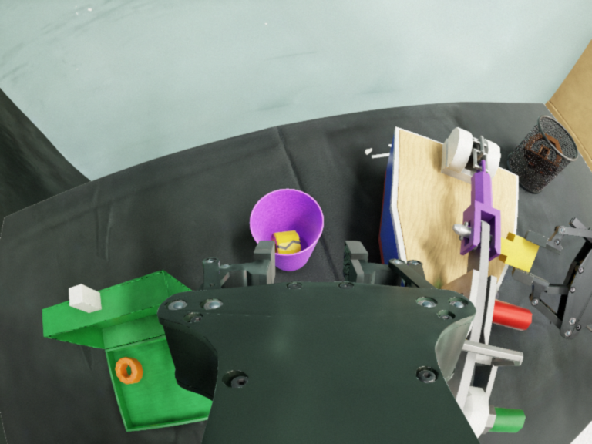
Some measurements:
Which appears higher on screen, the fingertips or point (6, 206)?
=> In the shot, point (6, 206) appears higher than the fingertips.
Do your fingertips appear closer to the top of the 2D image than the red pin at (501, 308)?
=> Yes.
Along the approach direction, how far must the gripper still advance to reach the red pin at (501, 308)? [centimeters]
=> 0.7 cm forward.
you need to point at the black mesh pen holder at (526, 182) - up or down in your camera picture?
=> Go up to aim at the black mesh pen holder at (526, 182).
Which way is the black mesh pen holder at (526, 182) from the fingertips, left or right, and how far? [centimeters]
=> Close to 35.0 cm to the right.
